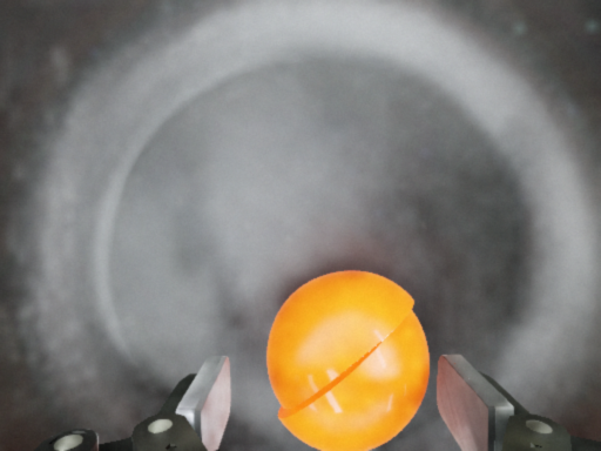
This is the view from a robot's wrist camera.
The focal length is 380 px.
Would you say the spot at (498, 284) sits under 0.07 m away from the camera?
Nope.

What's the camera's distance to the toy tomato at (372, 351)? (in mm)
116 mm from the camera.

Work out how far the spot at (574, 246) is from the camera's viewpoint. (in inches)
6.0 in.

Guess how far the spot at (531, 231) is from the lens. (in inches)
It's about 6.2 in away.

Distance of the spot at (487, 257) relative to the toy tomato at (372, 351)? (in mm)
~76 mm

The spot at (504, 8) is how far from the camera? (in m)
0.130 m or so.

